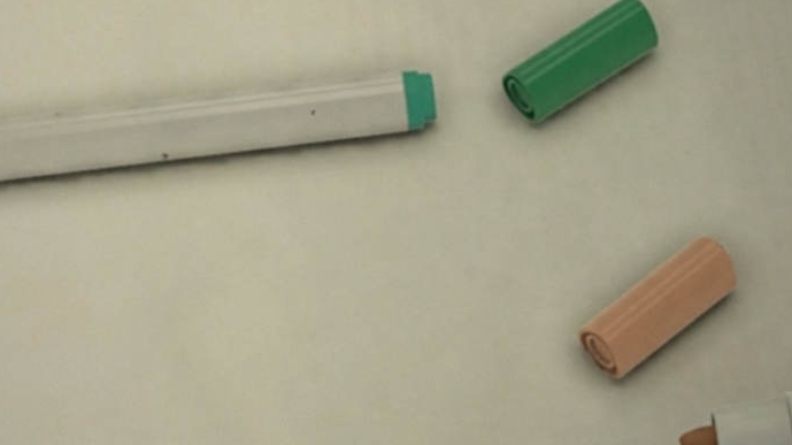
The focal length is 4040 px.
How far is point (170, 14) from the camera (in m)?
0.82
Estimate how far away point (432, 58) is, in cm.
81.5
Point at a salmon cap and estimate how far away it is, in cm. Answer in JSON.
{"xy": [708, 282], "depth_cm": 76.7}
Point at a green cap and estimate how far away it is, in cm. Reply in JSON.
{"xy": [576, 73], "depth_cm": 79.9}
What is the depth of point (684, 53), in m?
0.81
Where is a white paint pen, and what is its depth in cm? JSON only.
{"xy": [415, 97], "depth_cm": 79.7}
